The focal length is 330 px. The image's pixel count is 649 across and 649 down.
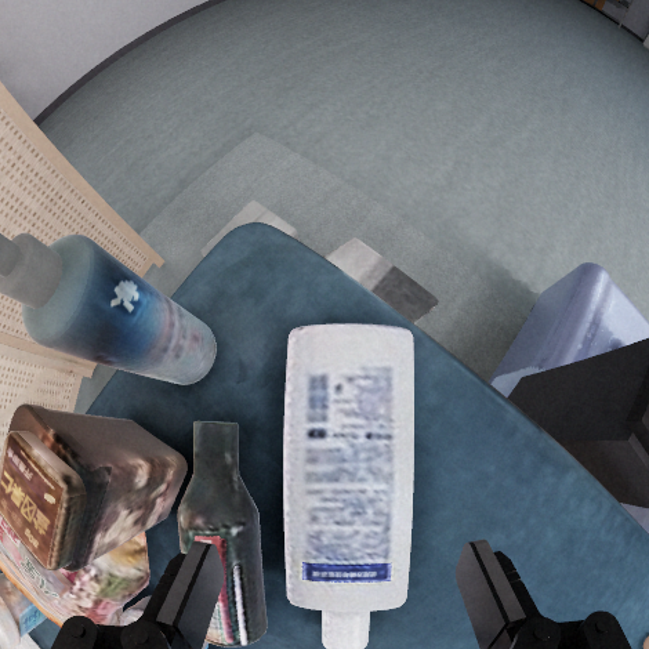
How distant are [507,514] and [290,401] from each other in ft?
0.563

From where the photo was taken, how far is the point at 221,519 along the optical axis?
0.475ft

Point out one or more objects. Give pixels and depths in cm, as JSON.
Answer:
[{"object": "blue pump bottle", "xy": [109, 310], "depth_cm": 10.6}, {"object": "white bottle", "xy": [354, 379], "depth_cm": 17.5}, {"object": "brown food package", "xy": [89, 490], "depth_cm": 9.7}]

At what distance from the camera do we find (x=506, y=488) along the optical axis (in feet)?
0.595

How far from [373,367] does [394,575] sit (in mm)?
123

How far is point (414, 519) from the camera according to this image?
0.593ft

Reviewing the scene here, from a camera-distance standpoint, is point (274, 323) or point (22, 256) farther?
point (274, 323)

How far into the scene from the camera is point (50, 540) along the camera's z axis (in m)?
0.079

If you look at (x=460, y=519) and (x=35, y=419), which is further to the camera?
(x=460, y=519)

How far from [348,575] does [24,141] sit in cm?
89.3

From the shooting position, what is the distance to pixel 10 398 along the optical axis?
24.49 inches

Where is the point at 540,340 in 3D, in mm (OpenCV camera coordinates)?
(480, 35, 614)

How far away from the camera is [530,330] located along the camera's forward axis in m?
0.717

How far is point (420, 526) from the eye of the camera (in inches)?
7.05

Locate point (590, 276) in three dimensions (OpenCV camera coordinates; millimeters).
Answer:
(626, -115, 584)

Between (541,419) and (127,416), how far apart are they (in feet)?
1.538

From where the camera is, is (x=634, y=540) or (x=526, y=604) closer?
(x=526, y=604)

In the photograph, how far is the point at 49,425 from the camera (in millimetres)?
107
